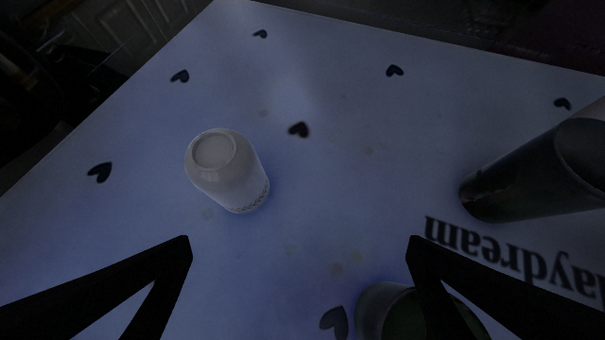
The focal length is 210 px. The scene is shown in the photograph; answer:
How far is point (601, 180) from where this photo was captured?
174 millimetres

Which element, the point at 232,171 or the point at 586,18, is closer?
the point at 232,171

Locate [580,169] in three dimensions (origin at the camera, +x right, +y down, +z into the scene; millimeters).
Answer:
(253, 0, 187)

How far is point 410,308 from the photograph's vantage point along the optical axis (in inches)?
7.92

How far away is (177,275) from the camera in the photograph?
8.4 centimetres

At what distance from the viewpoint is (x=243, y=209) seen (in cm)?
22.6

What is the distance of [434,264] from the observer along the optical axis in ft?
0.247

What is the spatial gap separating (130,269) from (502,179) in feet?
0.898

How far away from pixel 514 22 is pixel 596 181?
1.415 meters

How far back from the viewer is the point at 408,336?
0.192 meters

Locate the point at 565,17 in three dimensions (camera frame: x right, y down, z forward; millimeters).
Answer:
(992, -575, 776)

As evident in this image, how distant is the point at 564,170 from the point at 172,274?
0.252 metres

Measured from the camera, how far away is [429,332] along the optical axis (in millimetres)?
189

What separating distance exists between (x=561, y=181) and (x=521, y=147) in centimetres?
4.4

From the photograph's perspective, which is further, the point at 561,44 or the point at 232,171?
the point at 561,44

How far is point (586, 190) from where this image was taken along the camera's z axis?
143 mm

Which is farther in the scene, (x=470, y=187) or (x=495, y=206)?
(x=470, y=187)
